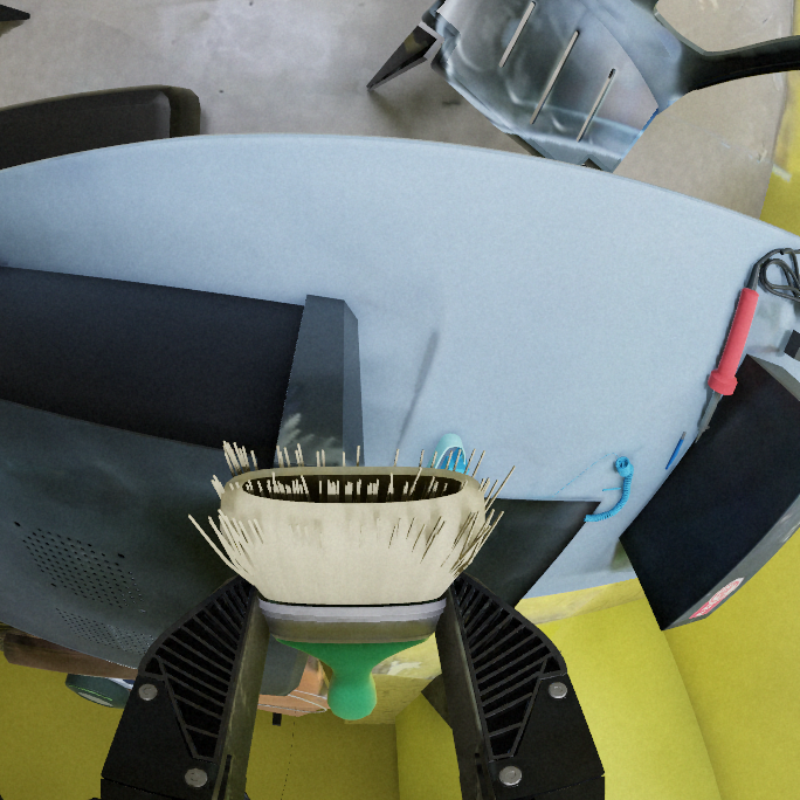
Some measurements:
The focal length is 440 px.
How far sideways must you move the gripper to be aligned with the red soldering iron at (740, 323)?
Right: 37.4 centimeters.
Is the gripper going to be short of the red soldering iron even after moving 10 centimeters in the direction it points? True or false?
True.
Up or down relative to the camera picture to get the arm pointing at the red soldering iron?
Up.
